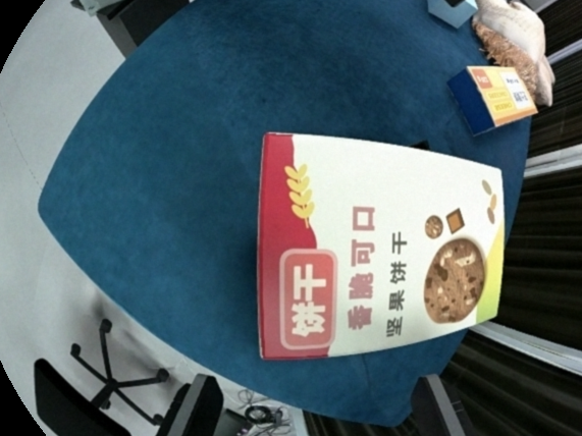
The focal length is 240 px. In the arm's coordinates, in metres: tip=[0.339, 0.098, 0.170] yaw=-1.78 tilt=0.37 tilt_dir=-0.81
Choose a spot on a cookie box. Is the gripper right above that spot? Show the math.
Cookie box: at (388, 275)
Spot straight below the gripper: (286, 297)
Error right in the image ≈ 0.035 m
Error up in the image ≈ 0.047 m
Image right, in the arm's axes = (cos(yaw), sin(yaw)) = (cos(-1.78), sin(-1.78)) = (-0.208, -0.978)
Image up, in the arm's axes = (-sin(yaw), cos(yaw)) = (0.978, -0.208)
Move = error right × image right + error up × image up = 0.035 × (-0.208, -0.978) + 0.047 × (0.978, -0.208) = (0.039, -0.044) m
Goal = tip + move = (0.339, 0.098) + (0.039, -0.044) = (0.378, 0.054) m
Length of the move = √(0.039² + (-0.044)²) = 0.059 m
Lined up (within 0.02 m)? 0.059 ≥ 0.02, so no
